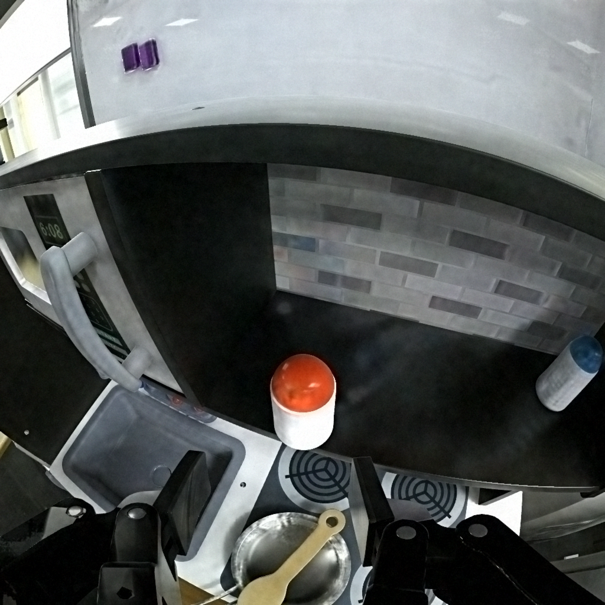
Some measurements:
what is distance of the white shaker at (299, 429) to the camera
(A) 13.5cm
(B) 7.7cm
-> A
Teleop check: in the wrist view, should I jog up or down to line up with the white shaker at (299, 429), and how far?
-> up 0.4cm
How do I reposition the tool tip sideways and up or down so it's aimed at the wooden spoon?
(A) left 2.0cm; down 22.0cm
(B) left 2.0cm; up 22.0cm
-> A
